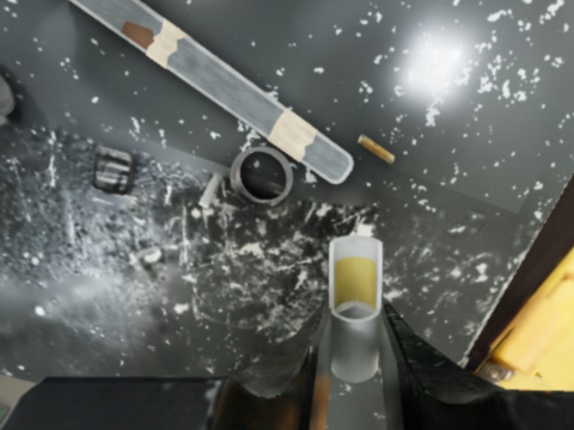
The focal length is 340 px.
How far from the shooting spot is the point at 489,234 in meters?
0.192

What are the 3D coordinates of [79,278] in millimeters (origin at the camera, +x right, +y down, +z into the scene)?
(-131, 45, 244)

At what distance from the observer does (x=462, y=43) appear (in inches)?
6.80

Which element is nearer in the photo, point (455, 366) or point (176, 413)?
point (176, 413)

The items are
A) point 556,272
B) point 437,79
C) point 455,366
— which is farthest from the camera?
point 556,272

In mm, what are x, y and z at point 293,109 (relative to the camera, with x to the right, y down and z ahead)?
(6, -57, 195)

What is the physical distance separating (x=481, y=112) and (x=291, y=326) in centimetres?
17.8

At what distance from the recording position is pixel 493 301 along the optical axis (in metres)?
0.201

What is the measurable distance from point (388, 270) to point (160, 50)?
0.570ft

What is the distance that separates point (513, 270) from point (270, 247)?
0.521ft

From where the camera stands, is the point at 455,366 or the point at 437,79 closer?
the point at 455,366

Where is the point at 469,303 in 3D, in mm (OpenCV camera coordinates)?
(124, 61, 204)

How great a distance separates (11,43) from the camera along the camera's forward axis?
0.213 metres

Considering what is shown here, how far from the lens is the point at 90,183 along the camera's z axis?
0.226m

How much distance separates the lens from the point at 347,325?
4.82 inches

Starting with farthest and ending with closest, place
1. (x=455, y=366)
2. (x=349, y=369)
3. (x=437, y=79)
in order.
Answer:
(x=437, y=79) → (x=349, y=369) → (x=455, y=366)

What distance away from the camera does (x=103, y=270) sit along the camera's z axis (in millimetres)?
240

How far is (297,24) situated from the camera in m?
0.185

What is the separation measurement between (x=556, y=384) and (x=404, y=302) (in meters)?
0.138

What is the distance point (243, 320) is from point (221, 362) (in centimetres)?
4.0

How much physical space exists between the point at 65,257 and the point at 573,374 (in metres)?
0.361

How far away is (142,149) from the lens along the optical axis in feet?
0.706

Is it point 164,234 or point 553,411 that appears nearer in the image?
point 553,411
